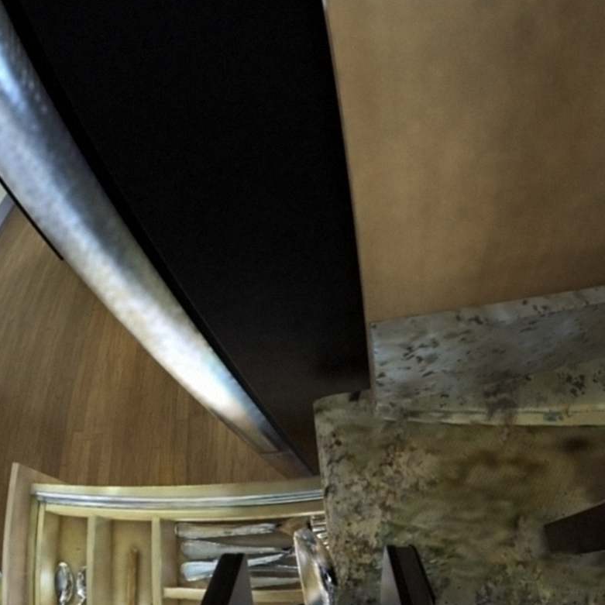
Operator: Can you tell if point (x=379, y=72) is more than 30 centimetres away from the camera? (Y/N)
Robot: N
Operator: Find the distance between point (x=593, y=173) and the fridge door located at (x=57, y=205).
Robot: 28.0 centimetres
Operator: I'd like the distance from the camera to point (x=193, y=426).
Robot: 132.9 centimetres
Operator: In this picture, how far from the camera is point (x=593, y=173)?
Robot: 15.4 centimetres
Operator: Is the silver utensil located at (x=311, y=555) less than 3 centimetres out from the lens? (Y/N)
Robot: N
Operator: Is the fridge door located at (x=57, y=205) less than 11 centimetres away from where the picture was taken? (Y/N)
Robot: N
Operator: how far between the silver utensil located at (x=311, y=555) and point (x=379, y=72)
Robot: 15.1 centimetres
